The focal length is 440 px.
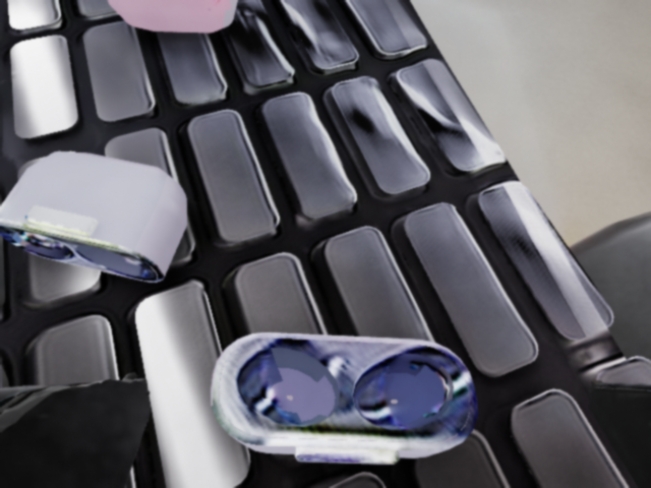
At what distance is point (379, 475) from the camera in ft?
0.417

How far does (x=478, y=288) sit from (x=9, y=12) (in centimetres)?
24.6

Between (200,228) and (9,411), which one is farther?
(200,228)

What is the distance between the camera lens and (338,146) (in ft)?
0.601

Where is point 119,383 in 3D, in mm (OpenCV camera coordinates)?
(-32, 22, 68)

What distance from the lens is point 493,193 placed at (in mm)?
168

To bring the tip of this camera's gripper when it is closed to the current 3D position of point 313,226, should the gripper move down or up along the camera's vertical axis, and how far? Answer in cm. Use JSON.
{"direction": "up", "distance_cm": 3.4}

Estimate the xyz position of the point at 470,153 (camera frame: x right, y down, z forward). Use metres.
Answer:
(0.058, -0.037, 0.178)

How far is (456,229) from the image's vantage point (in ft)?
0.523

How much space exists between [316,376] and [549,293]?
0.303ft

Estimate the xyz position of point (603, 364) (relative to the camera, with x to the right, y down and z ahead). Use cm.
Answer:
(8.8, 3.8, 13.9)

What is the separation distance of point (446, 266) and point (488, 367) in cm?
3.5

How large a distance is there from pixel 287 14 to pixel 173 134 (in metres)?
0.088

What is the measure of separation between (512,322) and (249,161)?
11.1 centimetres

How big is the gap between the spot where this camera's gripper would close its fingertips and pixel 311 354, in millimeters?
20

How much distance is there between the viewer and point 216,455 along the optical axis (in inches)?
4.79

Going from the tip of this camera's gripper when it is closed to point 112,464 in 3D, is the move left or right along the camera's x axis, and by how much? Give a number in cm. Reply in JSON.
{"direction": "left", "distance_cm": 3.8}

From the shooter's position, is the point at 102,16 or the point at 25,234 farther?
the point at 102,16

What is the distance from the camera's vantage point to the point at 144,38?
209 mm

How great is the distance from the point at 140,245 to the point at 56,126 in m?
0.087

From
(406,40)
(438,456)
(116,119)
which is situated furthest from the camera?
(406,40)

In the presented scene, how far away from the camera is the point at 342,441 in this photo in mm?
89

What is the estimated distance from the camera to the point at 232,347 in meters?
0.098

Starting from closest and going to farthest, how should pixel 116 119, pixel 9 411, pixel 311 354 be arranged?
pixel 9 411 → pixel 311 354 → pixel 116 119

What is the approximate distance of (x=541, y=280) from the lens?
15.2 centimetres

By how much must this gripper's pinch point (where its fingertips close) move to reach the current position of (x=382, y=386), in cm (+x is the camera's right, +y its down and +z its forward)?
(0.7, 0.7, 2.5)

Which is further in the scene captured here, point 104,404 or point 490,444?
point 490,444
